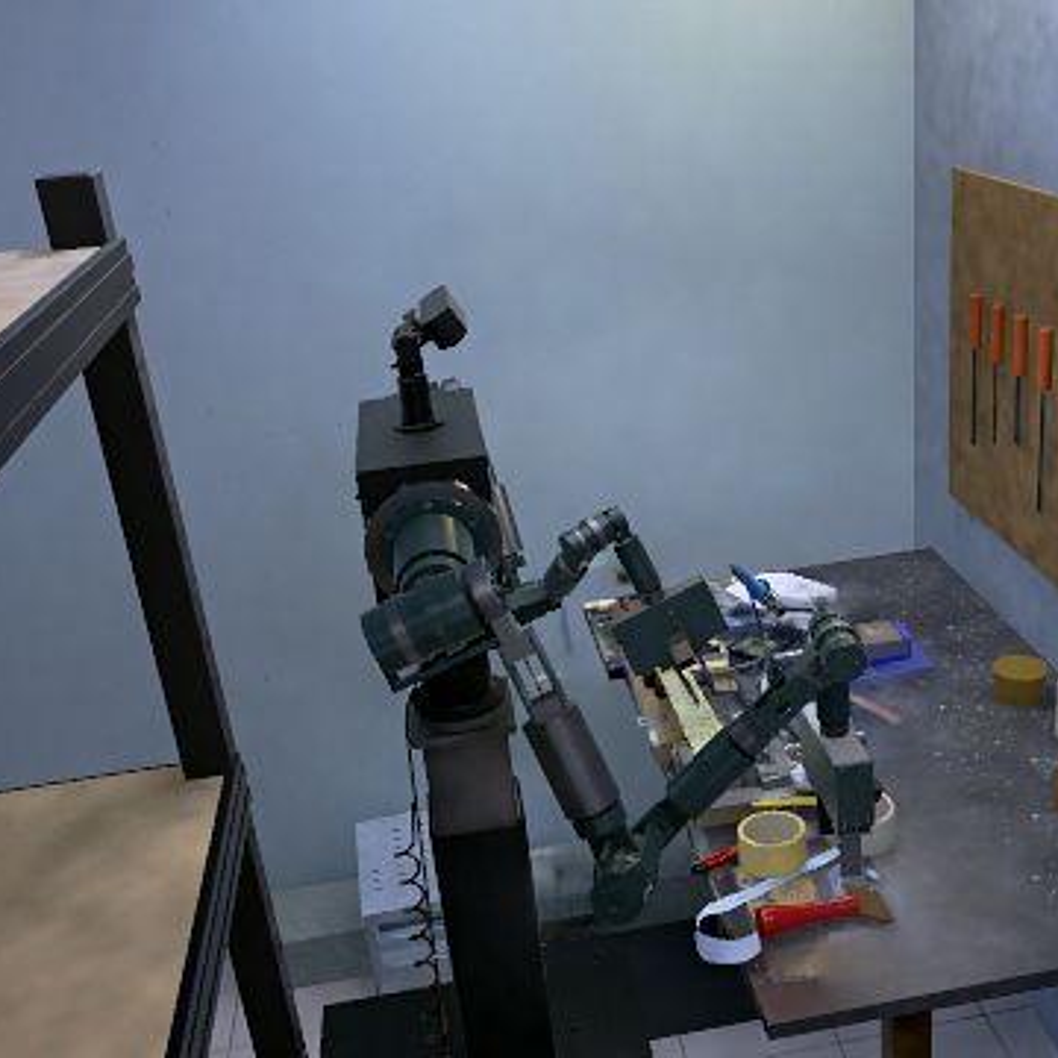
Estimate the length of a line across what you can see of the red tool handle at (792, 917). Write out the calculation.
True span ≈ 13.5 cm
Edge pixels: (755, 923), (860, 908)
Span in pixels = √((860 - 755)² + (923 - 908)²) = 106 px
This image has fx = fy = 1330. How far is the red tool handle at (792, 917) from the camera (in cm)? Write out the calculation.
Depth = focal length × true span / span in pixels = 1330 × 13.5 / 106 = 169.4 cm
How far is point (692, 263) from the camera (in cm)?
259.9
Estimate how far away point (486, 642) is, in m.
1.42
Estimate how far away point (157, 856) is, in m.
1.03
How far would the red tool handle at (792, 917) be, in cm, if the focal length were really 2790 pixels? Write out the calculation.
Depth = focal length × true span / span in pixels = 2790 × 13.5 / 106 = 355.3 cm
